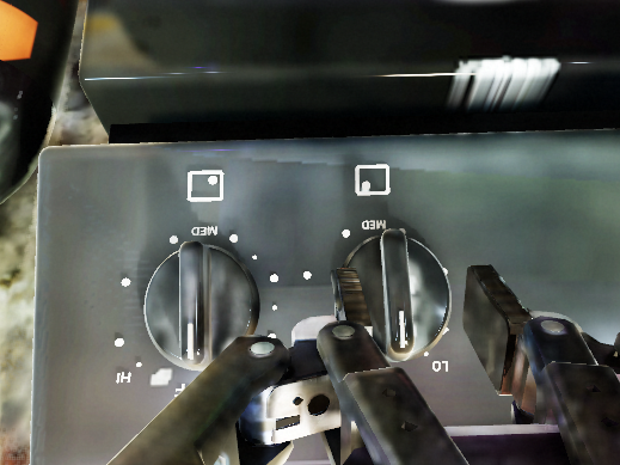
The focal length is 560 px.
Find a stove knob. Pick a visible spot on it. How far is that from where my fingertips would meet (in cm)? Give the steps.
Where the fingertips would meet: pixel (411, 295), depth ≈ 17.2 cm
Stove knob: pixel (208, 273), depth ≈ 21.5 cm
Forward = object depth − fingertip depth = 21.5 − 17.2 = 4.3 cm
Right of the fingertips ≈ -7.0 cm
Down from the fingertips ≈ -0.6 cm
Straight-line distance = √(forward² + right² + down²) = √(4.3² + (-7.0)² + (-0.6)²) = 8.2 cm
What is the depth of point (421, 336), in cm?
22.1
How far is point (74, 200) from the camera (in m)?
0.233
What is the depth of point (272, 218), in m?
0.233
